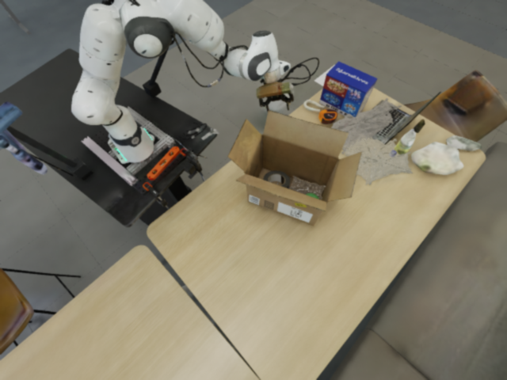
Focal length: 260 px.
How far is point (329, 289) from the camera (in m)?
1.052
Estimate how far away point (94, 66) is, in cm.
73.4
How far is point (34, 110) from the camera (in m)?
1.389
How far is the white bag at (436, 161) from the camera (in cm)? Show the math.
Actual size ≈ 16.1 cm
Opposite edges: (430, 143), (441, 174)
Size in pixels = √((441 - 430)² + (174 - 143)²) = 33 px
Depth = focal length × actual size / size in pixels = 260 × 16.1 / 33 = 126.8 cm
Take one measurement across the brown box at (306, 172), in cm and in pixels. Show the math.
Actual size ≈ 46.2 cm
Opposite edges: (230, 150), (353, 186)
Size in pixels = √((353 - 230)² + (186 - 150)²) = 128 px
